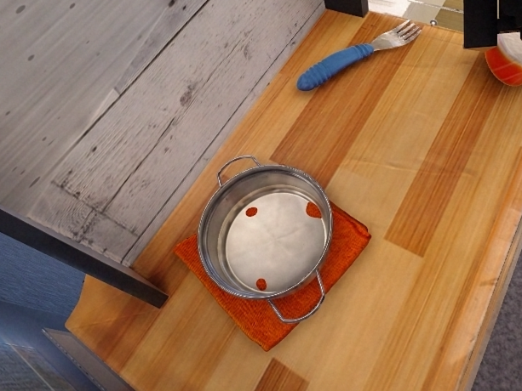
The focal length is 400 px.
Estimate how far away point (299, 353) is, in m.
0.269
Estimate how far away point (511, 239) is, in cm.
28.1
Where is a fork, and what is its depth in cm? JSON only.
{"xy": [330, 65], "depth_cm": 37.8}
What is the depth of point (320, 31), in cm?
42.8
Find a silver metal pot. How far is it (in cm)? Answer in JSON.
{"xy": [225, 243], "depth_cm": 31.2}
